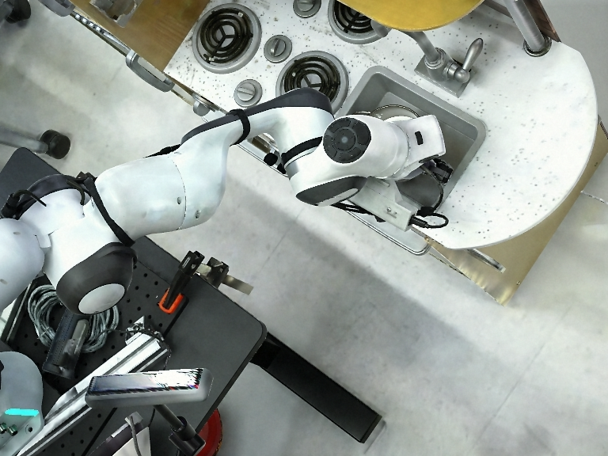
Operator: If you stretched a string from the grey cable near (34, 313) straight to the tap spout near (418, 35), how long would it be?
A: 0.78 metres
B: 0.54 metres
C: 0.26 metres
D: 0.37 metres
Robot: A
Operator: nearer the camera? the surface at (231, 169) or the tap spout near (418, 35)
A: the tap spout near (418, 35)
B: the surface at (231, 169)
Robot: A
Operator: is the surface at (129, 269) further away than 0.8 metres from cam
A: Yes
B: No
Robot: A
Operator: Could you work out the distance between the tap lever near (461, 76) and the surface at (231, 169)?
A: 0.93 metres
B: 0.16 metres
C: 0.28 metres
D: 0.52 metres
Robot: A
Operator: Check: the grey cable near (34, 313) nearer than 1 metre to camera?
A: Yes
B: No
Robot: B
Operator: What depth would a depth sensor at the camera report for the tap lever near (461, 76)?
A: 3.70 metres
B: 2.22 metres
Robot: B
